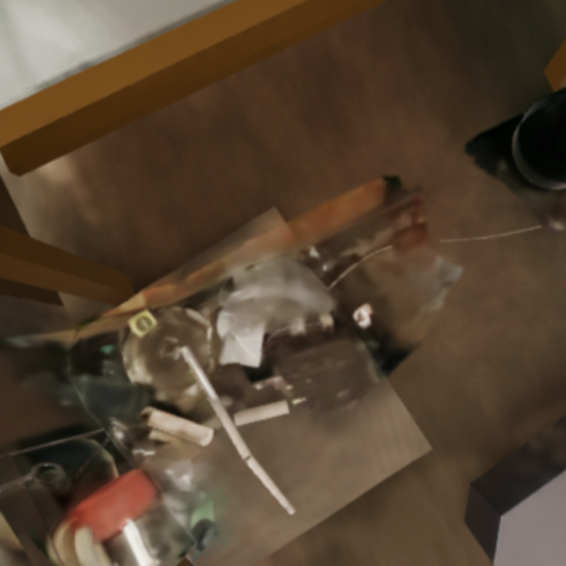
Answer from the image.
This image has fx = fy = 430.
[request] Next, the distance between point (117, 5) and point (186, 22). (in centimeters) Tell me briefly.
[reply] roughly 3.9 centimetres
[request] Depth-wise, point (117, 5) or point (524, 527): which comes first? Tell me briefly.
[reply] Point (117, 5) is in front.
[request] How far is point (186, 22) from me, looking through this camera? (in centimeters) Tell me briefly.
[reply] Maybe 29.7 centimetres.
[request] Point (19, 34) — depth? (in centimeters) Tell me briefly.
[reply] Maybe 31.0 centimetres.
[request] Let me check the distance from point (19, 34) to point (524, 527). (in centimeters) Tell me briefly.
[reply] It's about 87.3 centimetres.
